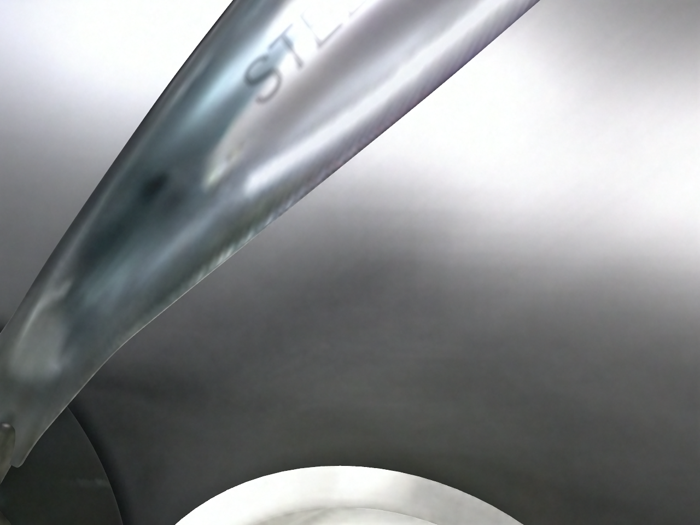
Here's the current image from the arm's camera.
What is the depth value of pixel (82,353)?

Measured from the camera, pixel (82,353) is 5.1 inches away.

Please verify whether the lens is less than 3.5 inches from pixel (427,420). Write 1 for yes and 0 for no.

0

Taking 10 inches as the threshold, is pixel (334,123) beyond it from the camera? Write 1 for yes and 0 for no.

0

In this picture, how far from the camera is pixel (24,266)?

Pixel (24,266) lies at roughly 8.4 inches from the camera.

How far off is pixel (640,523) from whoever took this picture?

The camera's distance to pixel (640,523) comes out to 7.9 inches.

